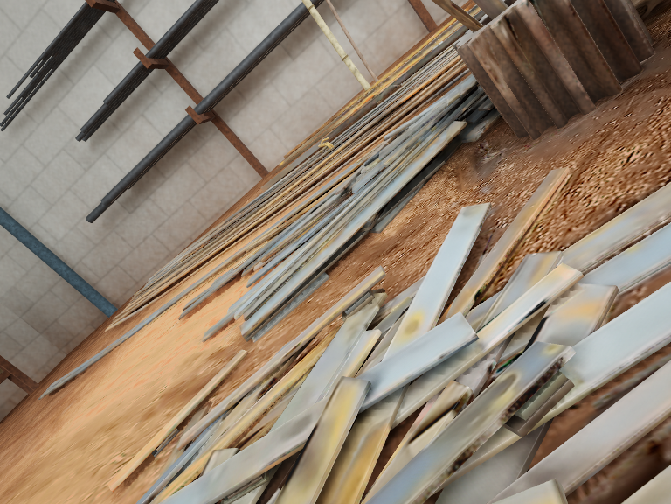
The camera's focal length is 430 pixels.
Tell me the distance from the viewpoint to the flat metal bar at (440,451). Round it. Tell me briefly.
Around 23 cm.
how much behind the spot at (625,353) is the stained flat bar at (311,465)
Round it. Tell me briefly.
Estimated 5 cm.
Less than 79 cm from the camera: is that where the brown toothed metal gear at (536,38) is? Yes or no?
yes
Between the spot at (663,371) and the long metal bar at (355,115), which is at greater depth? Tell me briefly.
The long metal bar at (355,115) is farther.
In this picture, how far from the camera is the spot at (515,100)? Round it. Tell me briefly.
I'd estimate 53 cm.
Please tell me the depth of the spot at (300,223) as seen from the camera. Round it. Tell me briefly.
I'd say 90 cm.
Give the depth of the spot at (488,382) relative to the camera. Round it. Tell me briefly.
I'd say 29 cm.
